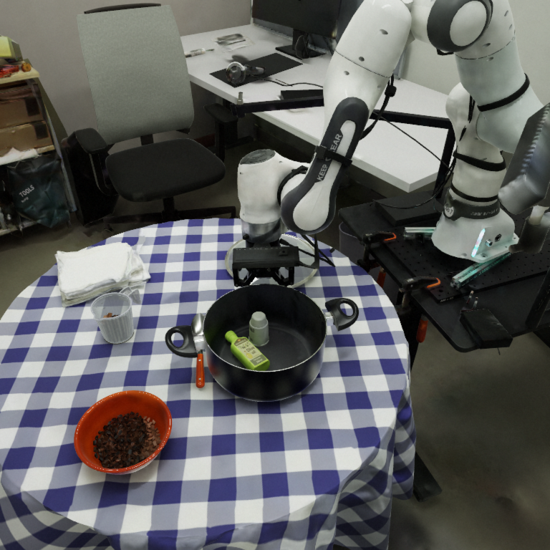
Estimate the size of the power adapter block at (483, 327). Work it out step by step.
Real size: about 10.3 cm
Edges: (468, 310), (500, 347)
Size in pixels = sqrt((500 - 468)^2 + (347 - 310)^2) = 49 px
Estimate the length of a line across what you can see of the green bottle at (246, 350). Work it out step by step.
Real size: about 4.3 cm
Edges: (238, 359), (253, 344)
Size in pixels = sqrt((253 - 238)^2 + (359 - 344)^2) = 21 px
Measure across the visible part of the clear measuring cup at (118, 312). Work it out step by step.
Real size: about 10.8 cm
Edges: (112, 293), (128, 340)
Size in pixels = sqrt((128 - 112)^2 + (340 - 293)^2) = 50 px
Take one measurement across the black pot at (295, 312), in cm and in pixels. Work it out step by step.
Real size: about 25.7 cm
Edges: (220, 297), (320, 367)
Size in pixels = sqrt((320 - 220)^2 + (367 - 297)^2) = 122 px
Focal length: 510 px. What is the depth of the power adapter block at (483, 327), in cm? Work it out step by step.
Distance = focal length * real size / size in pixels = 510 * 10.3 / 49 = 107.2 cm
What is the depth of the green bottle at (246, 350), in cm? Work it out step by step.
Distance = focal length * real size / size in pixels = 510 * 4.3 / 21 = 104.4 cm
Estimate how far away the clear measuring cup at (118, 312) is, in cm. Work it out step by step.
Distance = focal length * real size / size in pixels = 510 * 10.8 / 50 = 110.2 cm
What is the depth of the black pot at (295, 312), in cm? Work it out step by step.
Distance = focal length * real size / size in pixels = 510 * 25.7 / 122 = 107.4 cm
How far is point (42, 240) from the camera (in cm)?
264.4
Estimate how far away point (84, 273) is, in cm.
123.0
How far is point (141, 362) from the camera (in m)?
1.068
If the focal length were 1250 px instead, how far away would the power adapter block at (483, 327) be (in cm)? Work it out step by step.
Distance = focal length * real size / size in pixels = 1250 * 10.3 / 49 = 262.8 cm
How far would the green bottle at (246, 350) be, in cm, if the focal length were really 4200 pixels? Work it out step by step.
Distance = focal length * real size / size in pixels = 4200 * 4.3 / 21 = 860.0 cm
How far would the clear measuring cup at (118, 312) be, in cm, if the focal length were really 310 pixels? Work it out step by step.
Distance = focal length * real size / size in pixels = 310 * 10.8 / 50 = 67.0 cm
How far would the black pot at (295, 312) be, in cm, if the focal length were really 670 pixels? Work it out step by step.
Distance = focal length * real size / size in pixels = 670 * 25.7 / 122 = 141.1 cm
